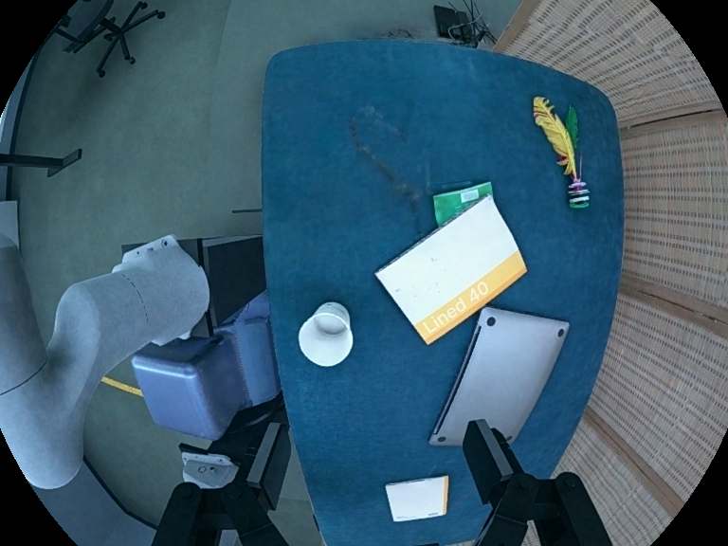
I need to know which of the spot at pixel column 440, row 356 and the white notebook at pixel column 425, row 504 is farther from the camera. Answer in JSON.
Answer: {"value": "white notebook at pixel column 425, row 504"}
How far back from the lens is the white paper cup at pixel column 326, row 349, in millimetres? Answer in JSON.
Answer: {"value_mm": 377}
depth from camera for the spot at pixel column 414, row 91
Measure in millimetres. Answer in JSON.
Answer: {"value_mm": 350}
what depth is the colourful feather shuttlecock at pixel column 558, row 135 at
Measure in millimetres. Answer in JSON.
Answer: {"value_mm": 344}
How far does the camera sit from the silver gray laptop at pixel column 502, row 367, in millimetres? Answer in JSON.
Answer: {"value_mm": 420}
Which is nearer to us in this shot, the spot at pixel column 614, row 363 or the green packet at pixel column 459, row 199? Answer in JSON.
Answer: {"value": "green packet at pixel column 459, row 199"}
